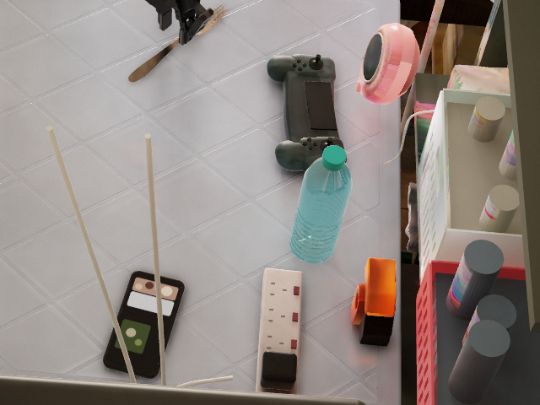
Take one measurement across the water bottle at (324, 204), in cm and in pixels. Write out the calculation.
True size ≈ 6.7 cm
Edge pixels: (298, 198), (345, 209)
Apparent size = sqrt((345 - 298)^2 + (209 - 198)^2) = 48 px
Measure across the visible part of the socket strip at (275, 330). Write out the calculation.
True size ≈ 5.5 cm
Edge pixels: (260, 330), (299, 332)
Apparent size = sqrt((299 - 260)^2 + (332 - 330)^2) = 39 px
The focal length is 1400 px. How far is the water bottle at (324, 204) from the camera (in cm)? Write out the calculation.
Depth = focal length * true size / apparent size = 1400 * 6.7 / 48 = 195.4 cm
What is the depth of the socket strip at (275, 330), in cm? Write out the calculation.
Depth = focal length * true size / apparent size = 1400 * 5.5 / 39 = 197.4 cm
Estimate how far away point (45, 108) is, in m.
2.149
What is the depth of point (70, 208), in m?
2.052
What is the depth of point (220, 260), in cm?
203.1
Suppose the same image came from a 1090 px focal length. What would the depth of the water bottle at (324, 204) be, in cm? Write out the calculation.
Depth = focal length * true size / apparent size = 1090 * 6.7 / 48 = 152.1 cm
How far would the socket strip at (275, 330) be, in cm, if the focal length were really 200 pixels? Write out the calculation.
Depth = focal length * true size / apparent size = 200 * 5.5 / 39 = 28.2 cm
